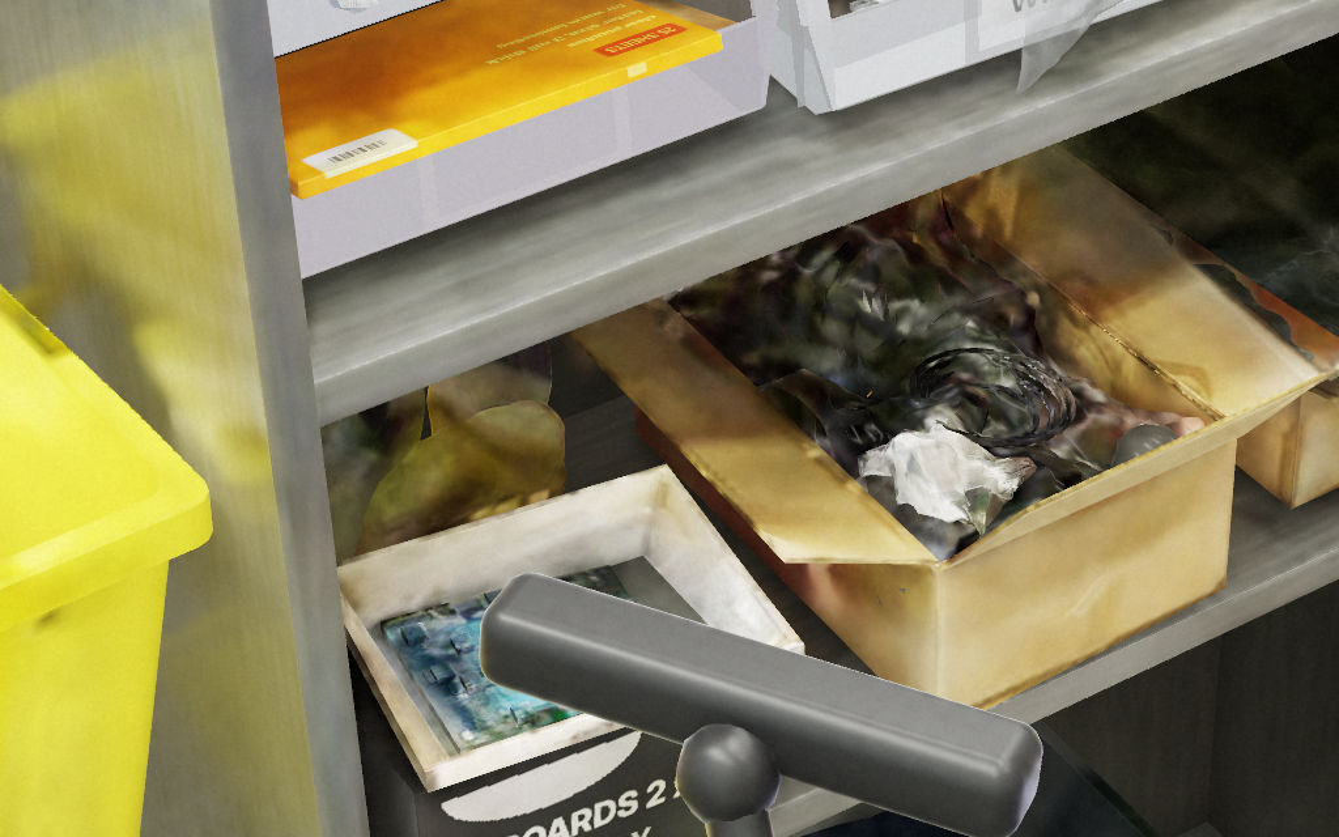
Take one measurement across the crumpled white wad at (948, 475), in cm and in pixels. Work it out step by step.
Real size: about 7.9 cm
Endpoints: (876, 448), (1009, 499)
Apparent size = sqrt((1009 - 876)^2 + (499 - 448)^2) = 142 px
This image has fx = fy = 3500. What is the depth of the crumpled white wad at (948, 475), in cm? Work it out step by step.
Distance from the camera = focal length * real size / apparent size = 3500 * 7.9 / 142 = 194.7 cm
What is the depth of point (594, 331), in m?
1.97
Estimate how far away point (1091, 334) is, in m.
2.03
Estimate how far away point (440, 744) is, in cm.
174.9
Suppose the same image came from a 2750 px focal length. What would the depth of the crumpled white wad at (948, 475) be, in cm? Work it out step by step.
Distance from the camera = focal length * real size / apparent size = 2750 * 7.9 / 142 = 153.0 cm
